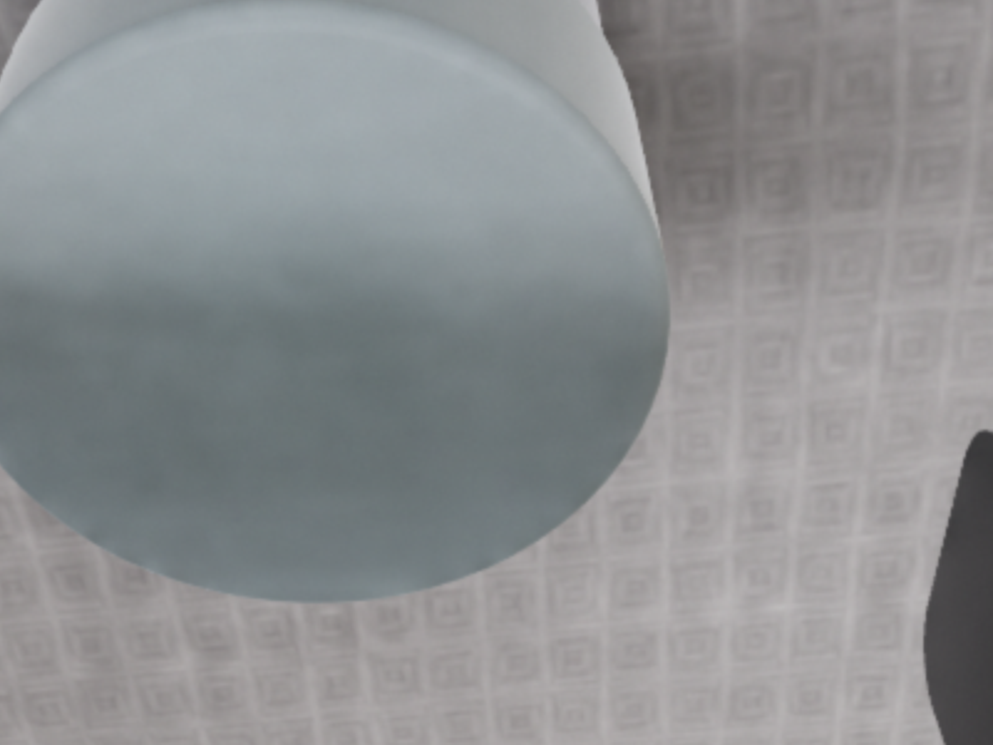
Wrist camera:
Let me know if the point at <296, 552> or the point at <338, 733> is nearer to the fingertips.
the point at <296, 552>
